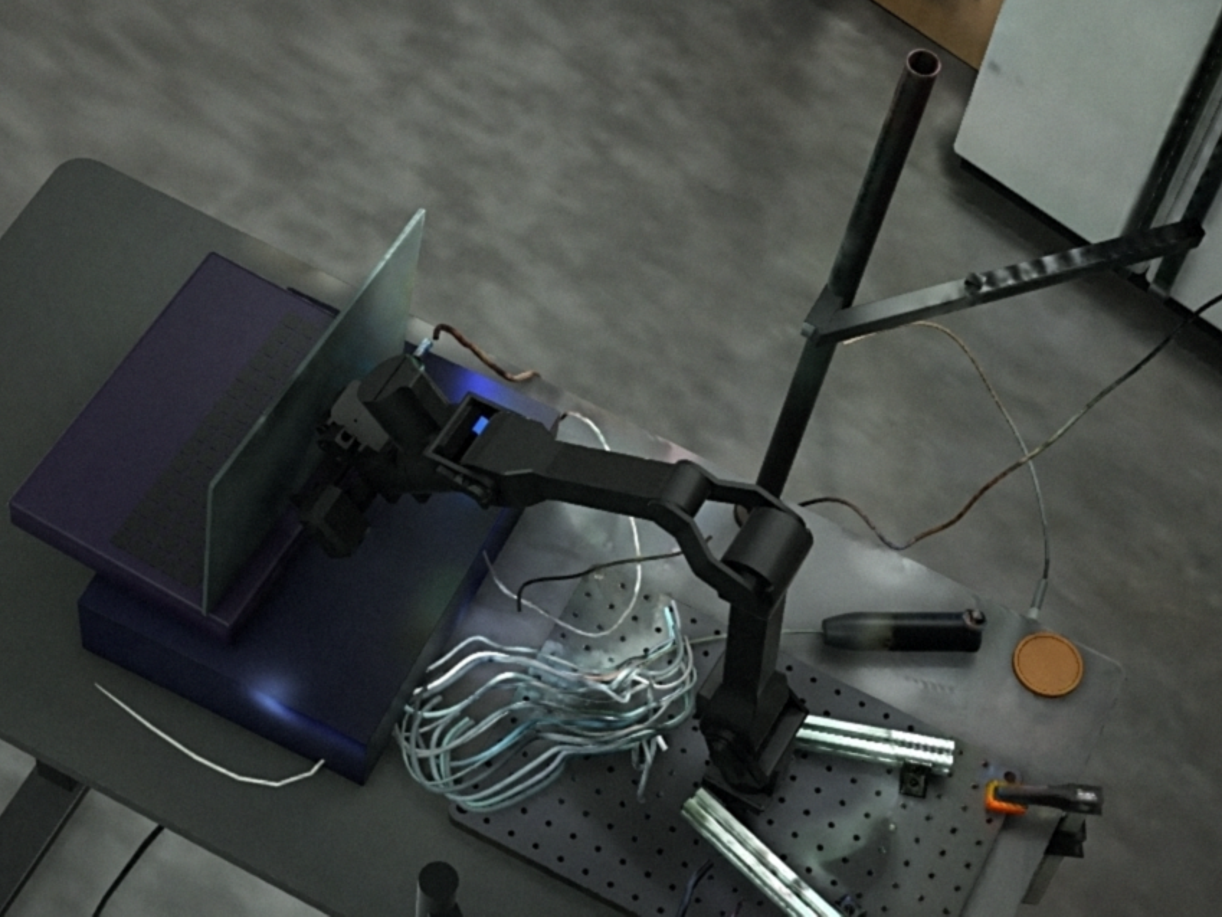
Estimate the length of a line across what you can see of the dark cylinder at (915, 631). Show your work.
Actual span ≈ 15.2 cm
Endpoints: (823, 631), (982, 631)
Apparent span = 982 − 823 = 159 px
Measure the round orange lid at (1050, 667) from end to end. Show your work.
Actual span ≈ 6.8 cm
Endpoints: (1017, 645), (1077, 685)
Apparent span = √((1077 − 1017)² + (685 − 645)²) = 72 px
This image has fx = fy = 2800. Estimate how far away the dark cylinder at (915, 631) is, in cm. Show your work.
Distance from the camera = focal length × actual span ÷ apparent span = 2800 × 15.2 ÷ 159 = 267.7 cm
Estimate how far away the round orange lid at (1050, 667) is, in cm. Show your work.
Distance from the camera = focal length × actual span ÷ apparent span = 2800 × 6.8 ÷ 72 = 264.4 cm
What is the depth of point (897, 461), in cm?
380.2
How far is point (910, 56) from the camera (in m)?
2.150
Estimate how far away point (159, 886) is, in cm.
343.4
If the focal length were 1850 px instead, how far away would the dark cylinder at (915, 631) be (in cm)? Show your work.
Distance from the camera = focal length × actual span ÷ apparent span = 1850 × 15.2 ÷ 159 = 176.9 cm
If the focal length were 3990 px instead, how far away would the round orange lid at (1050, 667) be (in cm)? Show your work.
Distance from the camera = focal length × actual span ÷ apparent span = 3990 × 6.8 ÷ 72 = 376.8 cm
